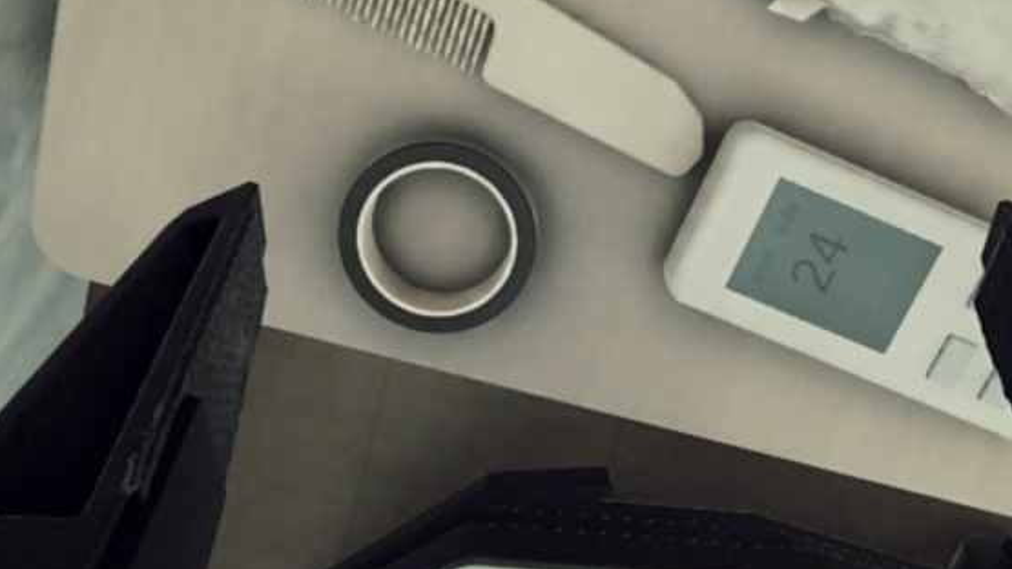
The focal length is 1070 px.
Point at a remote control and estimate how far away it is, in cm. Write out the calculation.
Pixel: (854, 283)
Opposite edges: (838, 366), (912, 189)
Apparent span = sqrt((912 - 838)^2 + (366 - 189)^2) = 192 px
Real span: about 5.1 cm
Depth = focal length * real span / apparent span = 1070 * 5.1 / 192 = 28.4 cm
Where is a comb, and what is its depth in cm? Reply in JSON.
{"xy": [540, 37], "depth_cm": 28.2}
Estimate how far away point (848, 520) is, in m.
0.876
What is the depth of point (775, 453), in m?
0.319
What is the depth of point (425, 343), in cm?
31.0
